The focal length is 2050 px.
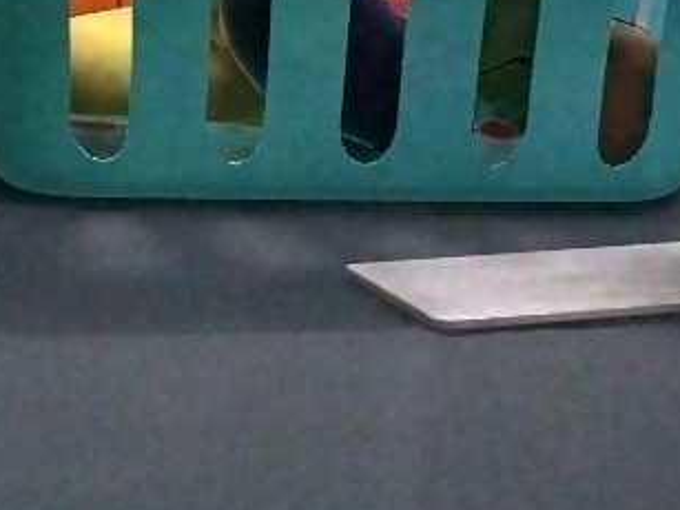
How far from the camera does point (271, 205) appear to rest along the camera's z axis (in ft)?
1.683

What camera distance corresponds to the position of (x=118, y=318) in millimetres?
405

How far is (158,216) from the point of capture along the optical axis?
1.626 feet

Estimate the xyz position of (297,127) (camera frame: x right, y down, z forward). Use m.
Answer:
(-0.010, -0.031, 0.497)

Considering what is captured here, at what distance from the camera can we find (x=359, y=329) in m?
0.403

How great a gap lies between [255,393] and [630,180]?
0.185 m

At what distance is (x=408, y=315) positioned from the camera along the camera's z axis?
1.359ft

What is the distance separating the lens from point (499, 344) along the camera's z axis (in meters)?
0.396

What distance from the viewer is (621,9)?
0.615m

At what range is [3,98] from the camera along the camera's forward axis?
0.492 metres

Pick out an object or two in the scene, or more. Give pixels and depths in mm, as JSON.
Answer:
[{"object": "toy cleaver", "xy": [539, 300], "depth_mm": 417}]

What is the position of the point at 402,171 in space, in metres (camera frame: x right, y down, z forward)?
(0.015, -0.020, 0.506)
